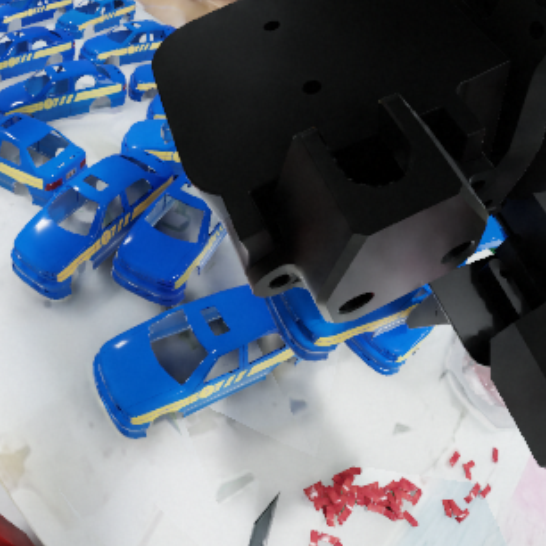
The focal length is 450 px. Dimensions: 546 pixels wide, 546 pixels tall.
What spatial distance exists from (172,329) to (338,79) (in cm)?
20.7

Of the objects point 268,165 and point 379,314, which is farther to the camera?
point 379,314

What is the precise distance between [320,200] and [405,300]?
0.123 metres

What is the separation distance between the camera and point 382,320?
0.556ft

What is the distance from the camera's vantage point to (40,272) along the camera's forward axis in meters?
0.246

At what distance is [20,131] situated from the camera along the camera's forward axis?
0.288m

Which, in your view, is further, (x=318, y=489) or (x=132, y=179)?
(x=132, y=179)

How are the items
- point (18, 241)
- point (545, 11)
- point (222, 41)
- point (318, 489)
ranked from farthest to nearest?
point (18, 241), point (318, 489), point (222, 41), point (545, 11)

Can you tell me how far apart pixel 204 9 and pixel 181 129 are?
1.858 feet

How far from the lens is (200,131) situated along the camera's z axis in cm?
7.2

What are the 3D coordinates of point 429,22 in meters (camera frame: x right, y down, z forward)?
(0.025, -0.046, 0.070)

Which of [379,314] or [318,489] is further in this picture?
[318,489]

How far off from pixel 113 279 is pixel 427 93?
0.247 meters

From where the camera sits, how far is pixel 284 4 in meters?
0.080

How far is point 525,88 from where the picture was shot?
0.063 m

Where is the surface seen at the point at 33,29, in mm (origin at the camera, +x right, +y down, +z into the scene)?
(-277, -263, 407)

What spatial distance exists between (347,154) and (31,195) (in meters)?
0.297

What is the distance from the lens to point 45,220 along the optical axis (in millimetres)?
260

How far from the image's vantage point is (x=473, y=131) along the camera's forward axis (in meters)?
0.060

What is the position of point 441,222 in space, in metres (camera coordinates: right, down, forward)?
(0.021, -0.007, 0.053)

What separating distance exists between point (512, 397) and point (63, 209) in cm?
29.3

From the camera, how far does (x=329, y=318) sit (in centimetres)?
7.0

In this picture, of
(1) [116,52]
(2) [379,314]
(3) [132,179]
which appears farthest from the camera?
(1) [116,52]
